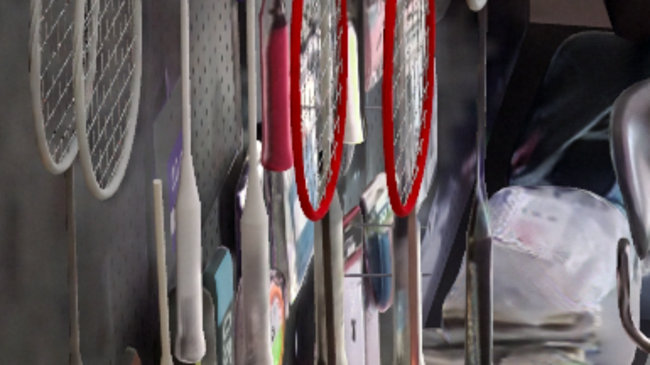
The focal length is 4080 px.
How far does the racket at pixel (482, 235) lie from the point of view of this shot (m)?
3.81m
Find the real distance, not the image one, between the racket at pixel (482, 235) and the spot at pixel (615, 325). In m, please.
1.78m
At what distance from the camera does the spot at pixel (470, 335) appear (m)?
3.86m
